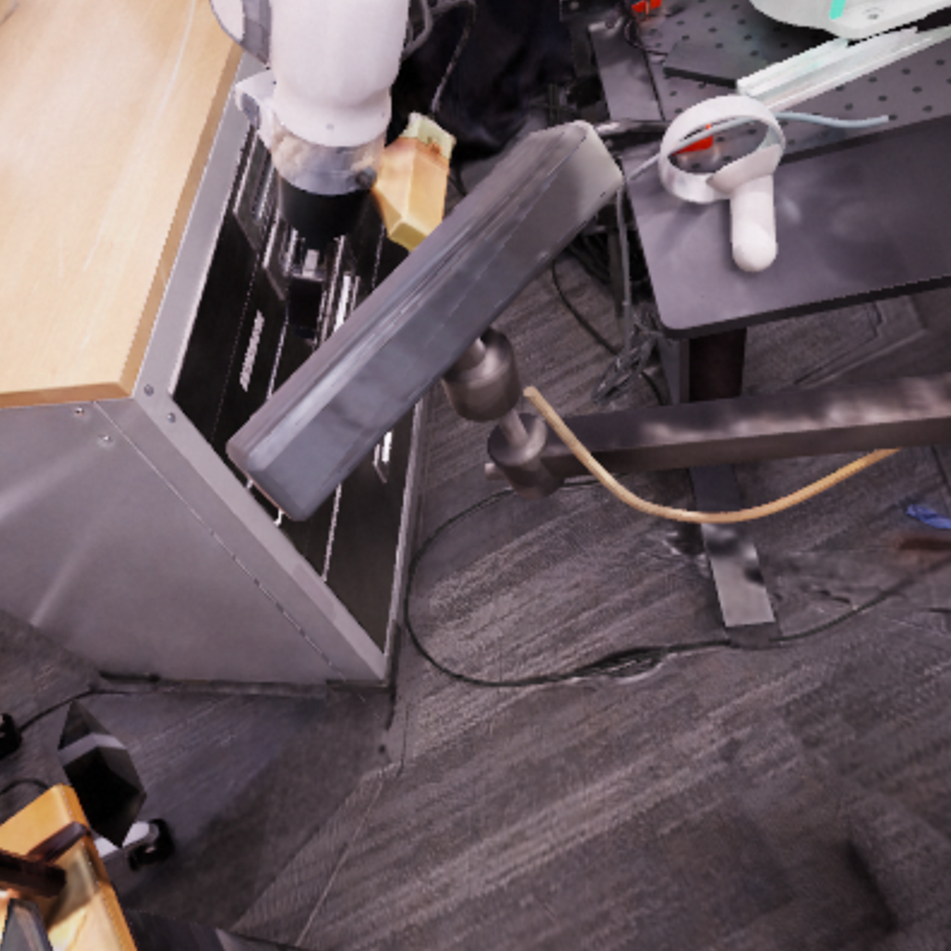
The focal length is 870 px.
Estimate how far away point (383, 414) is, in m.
0.290
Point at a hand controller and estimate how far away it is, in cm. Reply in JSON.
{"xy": [760, 229], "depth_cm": 66.8}
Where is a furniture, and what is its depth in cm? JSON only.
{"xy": [212, 306], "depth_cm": 78.0}
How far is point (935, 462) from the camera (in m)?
1.309
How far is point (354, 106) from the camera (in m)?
0.597
